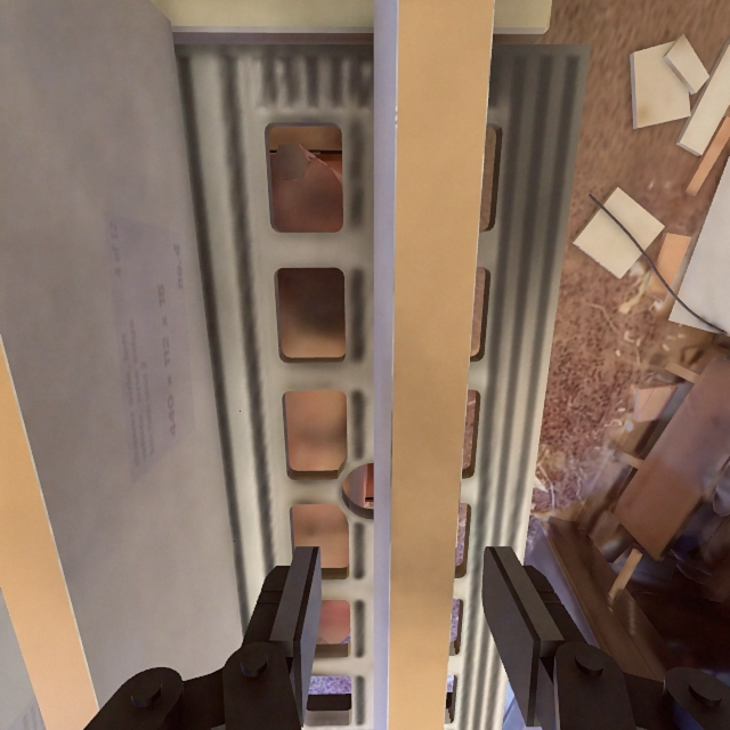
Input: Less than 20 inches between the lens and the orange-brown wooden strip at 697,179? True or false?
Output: False
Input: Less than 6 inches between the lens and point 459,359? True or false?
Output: True
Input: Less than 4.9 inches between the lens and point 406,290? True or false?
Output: True
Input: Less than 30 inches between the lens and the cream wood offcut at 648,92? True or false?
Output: False
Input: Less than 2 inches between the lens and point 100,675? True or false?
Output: False
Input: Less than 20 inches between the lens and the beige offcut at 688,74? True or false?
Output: False
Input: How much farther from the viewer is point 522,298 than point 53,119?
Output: 3.9 inches
